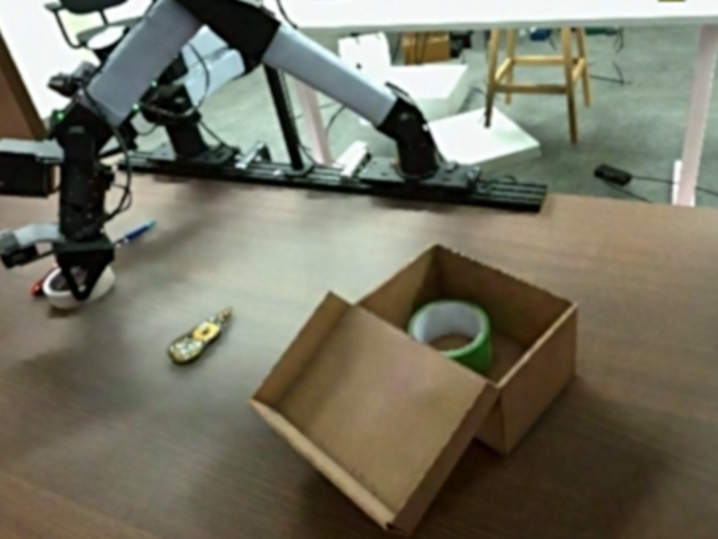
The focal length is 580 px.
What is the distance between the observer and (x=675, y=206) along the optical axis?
804 mm

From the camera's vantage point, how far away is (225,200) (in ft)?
3.526

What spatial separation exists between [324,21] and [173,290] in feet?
4.041

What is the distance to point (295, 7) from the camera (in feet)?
6.610

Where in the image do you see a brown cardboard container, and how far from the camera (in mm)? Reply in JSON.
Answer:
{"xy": [382, 452], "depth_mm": 519}

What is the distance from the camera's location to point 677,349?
24.02 inches

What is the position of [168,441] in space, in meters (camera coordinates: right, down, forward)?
(-0.202, 0.183, 0.662)

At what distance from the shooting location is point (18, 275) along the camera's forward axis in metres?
1.002

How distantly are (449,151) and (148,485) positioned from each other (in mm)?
2124

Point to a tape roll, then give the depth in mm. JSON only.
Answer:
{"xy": [53, 286], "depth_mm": 923}

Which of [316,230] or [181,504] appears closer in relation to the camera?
[181,504]

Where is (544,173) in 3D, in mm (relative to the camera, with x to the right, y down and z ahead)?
(784, -407, 2331)

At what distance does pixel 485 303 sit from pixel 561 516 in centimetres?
24.1

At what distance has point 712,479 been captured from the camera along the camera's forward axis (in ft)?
1.631

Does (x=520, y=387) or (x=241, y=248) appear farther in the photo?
(x=241, y=248)

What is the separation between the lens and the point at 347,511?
55.2 cm

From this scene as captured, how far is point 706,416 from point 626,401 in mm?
72

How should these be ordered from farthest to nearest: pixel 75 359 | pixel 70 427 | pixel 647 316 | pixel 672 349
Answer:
pixel 75 359 > pixel 70 427 > pixel 647 316 > pixel 672 349

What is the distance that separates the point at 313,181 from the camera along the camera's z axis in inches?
40.53
